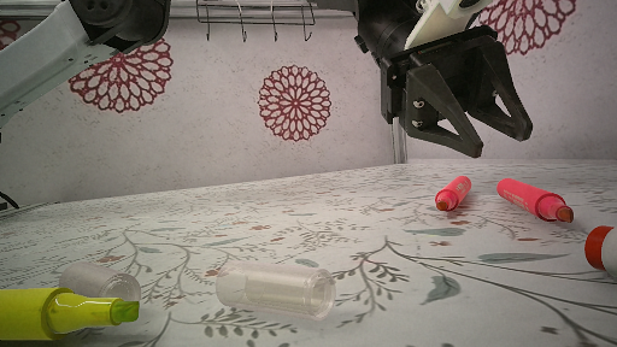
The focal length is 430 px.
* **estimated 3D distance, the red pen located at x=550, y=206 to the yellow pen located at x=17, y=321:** 8.8 inches
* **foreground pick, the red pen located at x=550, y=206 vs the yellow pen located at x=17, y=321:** the yellow pen
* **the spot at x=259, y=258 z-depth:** 8.1 inches
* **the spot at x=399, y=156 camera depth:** 39.5 inches
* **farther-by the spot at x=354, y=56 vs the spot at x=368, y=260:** 32.1 inches
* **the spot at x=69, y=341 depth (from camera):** 5.0 inches
